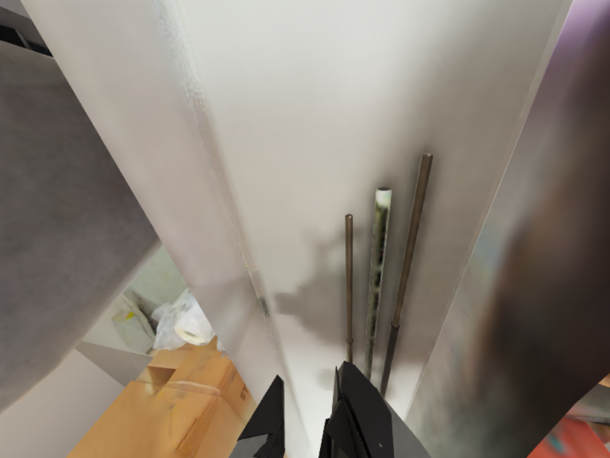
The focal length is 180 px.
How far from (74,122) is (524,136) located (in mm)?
213

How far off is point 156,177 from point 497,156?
0.131m

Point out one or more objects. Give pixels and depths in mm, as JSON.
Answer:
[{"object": "thin rod", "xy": [349, 298], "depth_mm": 119}]

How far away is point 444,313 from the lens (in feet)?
0.374

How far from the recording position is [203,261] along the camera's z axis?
0.095 m

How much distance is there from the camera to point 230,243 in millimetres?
115

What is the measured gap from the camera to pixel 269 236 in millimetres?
114

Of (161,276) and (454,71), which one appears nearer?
(454,71)

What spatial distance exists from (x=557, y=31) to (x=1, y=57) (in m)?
0.216

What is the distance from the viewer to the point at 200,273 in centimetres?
9.3

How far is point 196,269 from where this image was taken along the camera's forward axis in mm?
91

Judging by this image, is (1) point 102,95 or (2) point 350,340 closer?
(1) point 102,95

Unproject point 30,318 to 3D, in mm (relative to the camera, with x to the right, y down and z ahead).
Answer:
(-130, 42, 87)

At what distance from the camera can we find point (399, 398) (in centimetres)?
18.0

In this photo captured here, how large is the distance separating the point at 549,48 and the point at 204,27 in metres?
0.114

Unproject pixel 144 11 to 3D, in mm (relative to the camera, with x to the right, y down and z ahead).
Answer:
(-58, -78, 67)

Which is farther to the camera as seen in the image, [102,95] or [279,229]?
[279,229]

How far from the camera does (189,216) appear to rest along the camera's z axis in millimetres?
86
